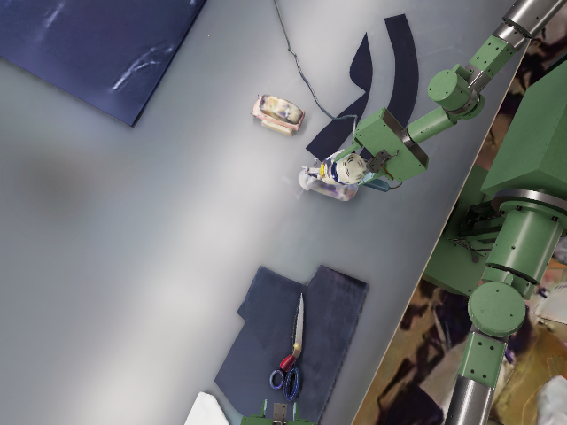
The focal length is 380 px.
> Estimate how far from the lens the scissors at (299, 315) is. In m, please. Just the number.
1.045
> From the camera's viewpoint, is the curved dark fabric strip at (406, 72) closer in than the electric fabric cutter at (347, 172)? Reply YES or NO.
NO.
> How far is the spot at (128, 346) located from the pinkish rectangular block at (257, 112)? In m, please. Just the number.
0.749
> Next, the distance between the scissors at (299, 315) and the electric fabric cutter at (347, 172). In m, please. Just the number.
0.424
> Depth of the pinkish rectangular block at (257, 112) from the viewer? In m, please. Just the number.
1.100
